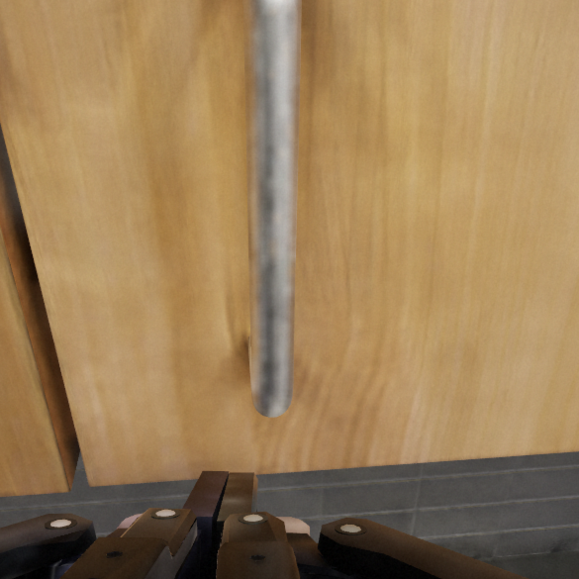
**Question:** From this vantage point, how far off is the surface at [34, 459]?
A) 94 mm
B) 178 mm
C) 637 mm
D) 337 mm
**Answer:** B

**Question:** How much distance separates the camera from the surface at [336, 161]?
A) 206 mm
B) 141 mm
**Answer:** B

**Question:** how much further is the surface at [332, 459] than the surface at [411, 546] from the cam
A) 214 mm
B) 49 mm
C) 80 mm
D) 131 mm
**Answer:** C

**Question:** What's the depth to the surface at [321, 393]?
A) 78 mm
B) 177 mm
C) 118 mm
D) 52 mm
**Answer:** B

